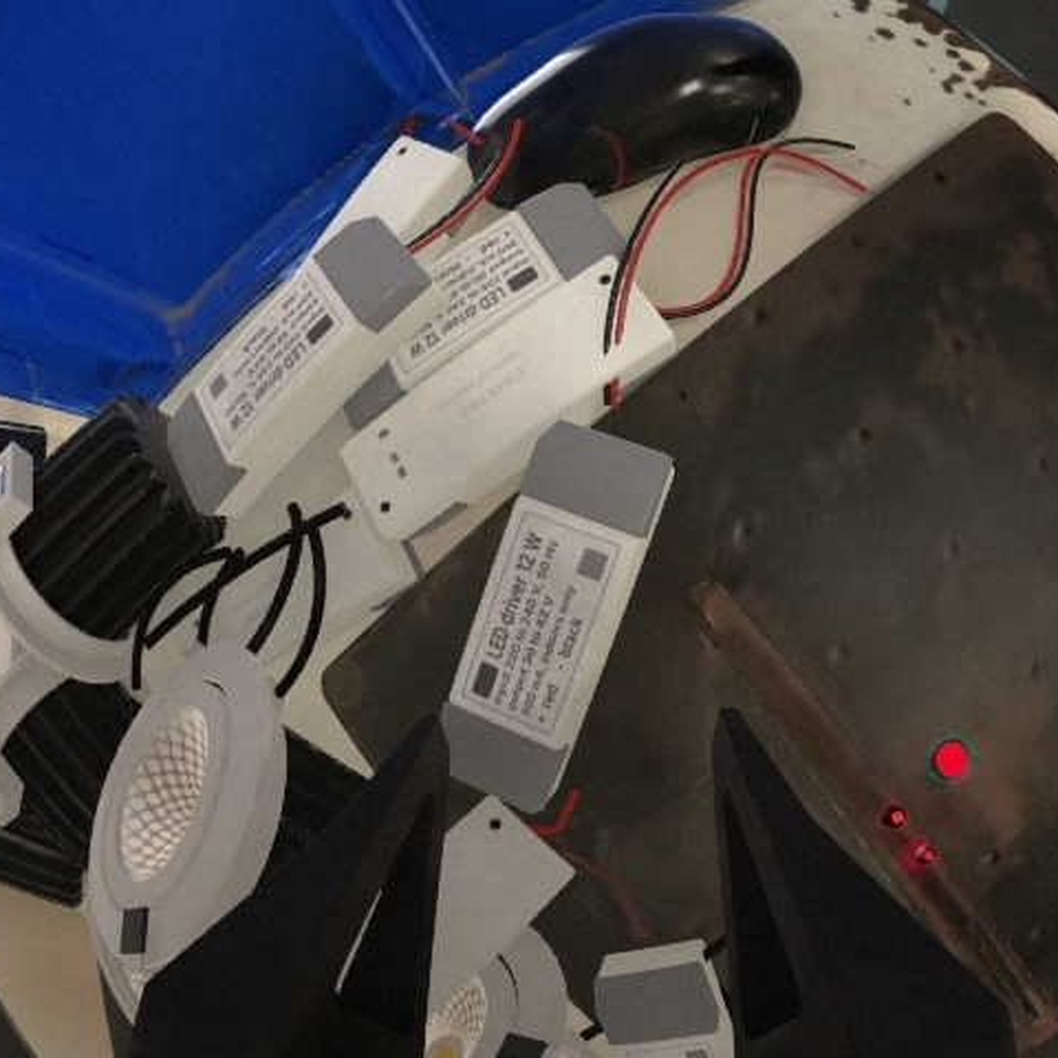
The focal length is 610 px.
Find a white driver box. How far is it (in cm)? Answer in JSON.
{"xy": [532, 649], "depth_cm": 13.6}
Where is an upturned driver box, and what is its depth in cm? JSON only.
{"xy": [547, 338], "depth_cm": 14.9}
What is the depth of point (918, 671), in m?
0.141
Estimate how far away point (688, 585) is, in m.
0.153
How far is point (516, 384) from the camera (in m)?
0.149
